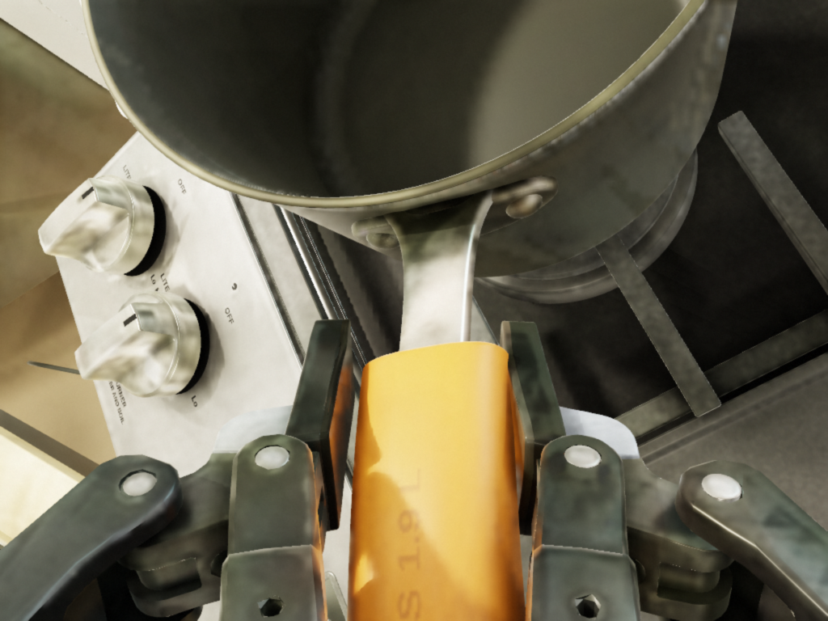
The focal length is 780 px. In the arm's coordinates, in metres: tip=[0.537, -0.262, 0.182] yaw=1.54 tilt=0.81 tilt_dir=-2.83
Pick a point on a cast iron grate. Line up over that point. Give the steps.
Cast iron grate: pixel (676, 403)
Going straight down, the gripper lands at: (566, 424)
Offset right in the picture ~ 0.046 m
Offset up in the picture ~ 0.005 m
Picture right, in the arm's axes = (cos(yaw), sin(yaw)) = (cos(1.54), sin(1.54)) = (0.031, 1.000)
Picture up, in the arm's axes = (-sin(yaw), cos(yaw)) = (-1.000, 0.031)
Move = offset right * picture right + offset up * picture up = 0.046 * (0.031, 1.000) + 0.005 * (-1.000, 0.031) = (-0.004, 0.046) m
Goal = tip + move = (0.537, -0.262) + (-0.004, 0.046) = (0.533, -0.216) m
Distance to move = sqrt((-0.004)**2 + 0.046**2) = 0.046 m
Already lined up (within 0.02 m)? 0.046 >= 0.02, so no
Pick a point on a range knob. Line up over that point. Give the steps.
Range knob: pixel (81, 224)
Going straight down, the gripper lands at: (566, 424)
Offset right in the picture ~ -0.222 m
Offset up in the picture ~ 0.098 m
Picture right, in the arm's axes = (cos(yaw), sin(yaw)) = (cos(1.54), sin(1.54)) = (0.031, 1.000)
Picture up, in the arm's axes = (-sin(yaw), cos(yaw)) = (-1.000, 0.031)
Move = offset right * picture right + offset up * picture up = -0.222 * (0.031, 1.000) + 0.098 * (-1.000, 0.031) = (-0.105, -0.219) m
Goal = tip + move = (0.537, -0.262) + (-0.105, -0.219) = (0.432, -0.481) m
Distance to move = sqrt((-0.105)**2 + (-0.219)**2) = 0.243 m
Already lined up (within 0.02 m)? 0.243 >= 0.02, so no
